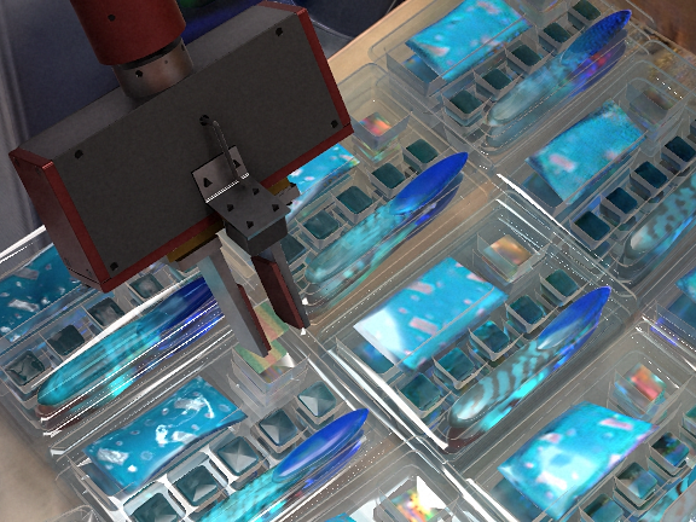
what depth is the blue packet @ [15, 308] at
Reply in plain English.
The blue packet @ [15, 308] has a depth from the camera of 0.98 metres.
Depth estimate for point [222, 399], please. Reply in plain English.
The camera sees point [222, 399] at a depth of 0.95 metres.
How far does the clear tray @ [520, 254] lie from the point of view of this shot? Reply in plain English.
Relative to the camera, the clear tray @ [520, 254] sits at a depth of 1.03 metres.
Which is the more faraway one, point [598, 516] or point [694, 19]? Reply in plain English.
In this photo, of point [598, 516] and point [694, 19], the more distant one is point [694, 19].
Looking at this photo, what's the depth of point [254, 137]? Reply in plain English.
The picture puts point [254, 137] at a depth of 0.89 metres.
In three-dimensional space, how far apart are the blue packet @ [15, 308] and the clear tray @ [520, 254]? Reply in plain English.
Going straight from the blue packet @ [15, 308] to the clear tray @ [520, 254] covers 0.29 metres.
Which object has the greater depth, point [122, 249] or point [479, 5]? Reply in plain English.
Of point [122, 249] and point [479, 5], the one farther from the camera is point [479, 5].
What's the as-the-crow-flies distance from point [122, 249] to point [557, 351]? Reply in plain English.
The Euclidean distance from point [122, 249] to point [557, 351] measures 0.26 metres.
